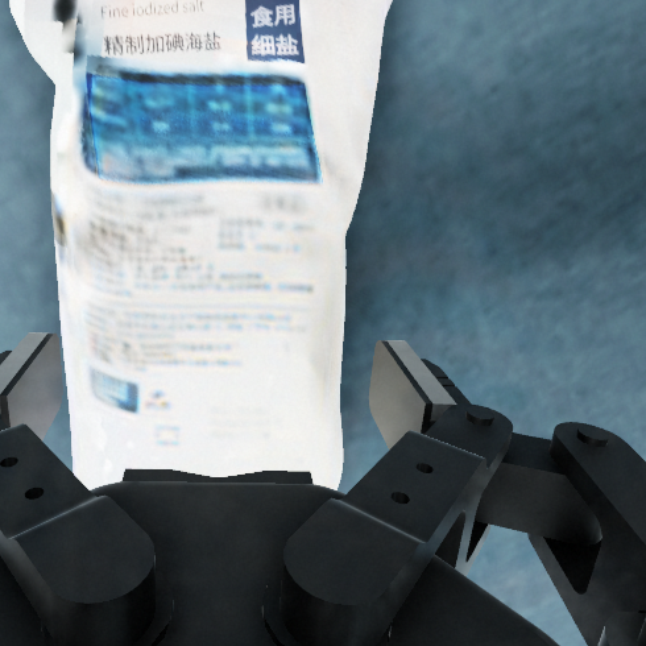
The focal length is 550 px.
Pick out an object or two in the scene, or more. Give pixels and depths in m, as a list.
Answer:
- white pouch (234, 100): 0.147 m

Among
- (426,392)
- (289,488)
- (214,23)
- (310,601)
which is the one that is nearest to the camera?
(310,601)

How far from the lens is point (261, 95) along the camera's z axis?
149mm

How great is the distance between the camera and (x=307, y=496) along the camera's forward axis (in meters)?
0.086

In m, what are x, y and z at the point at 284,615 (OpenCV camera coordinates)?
(-0.005, 0.033, 0.063)

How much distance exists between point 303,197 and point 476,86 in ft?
0.278

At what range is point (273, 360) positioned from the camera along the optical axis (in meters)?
0.164

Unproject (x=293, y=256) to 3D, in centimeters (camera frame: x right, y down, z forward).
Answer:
(-1.0, -1.9, 15.4)

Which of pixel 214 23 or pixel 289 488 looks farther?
pixel 214 23

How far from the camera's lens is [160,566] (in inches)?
2.72

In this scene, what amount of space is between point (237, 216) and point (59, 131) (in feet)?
0.195

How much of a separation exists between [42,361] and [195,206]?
57mm

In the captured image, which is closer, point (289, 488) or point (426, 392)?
point (289, 488)

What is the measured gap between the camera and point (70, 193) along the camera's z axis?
0.481 ft

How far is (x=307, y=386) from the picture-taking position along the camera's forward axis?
169 millimetres

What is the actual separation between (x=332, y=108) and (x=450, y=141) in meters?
0.061

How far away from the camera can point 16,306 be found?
0.191m

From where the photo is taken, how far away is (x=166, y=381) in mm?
160
